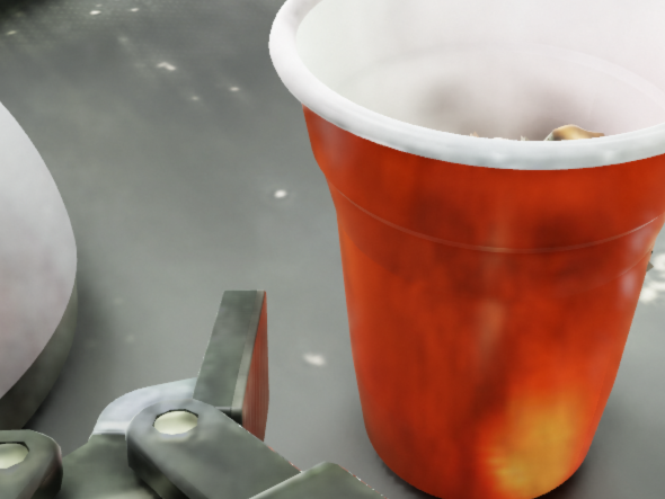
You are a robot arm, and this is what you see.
**In the end effector's frame, what displacement reaches the spot at pixel (21, 186)?
[a] 101 millimeters to the right, 8 millimeters up and 47 millimeters forward
[b] 101 millimeters to the left, 8 millimeters up and 47 millimeters forward**
[b]

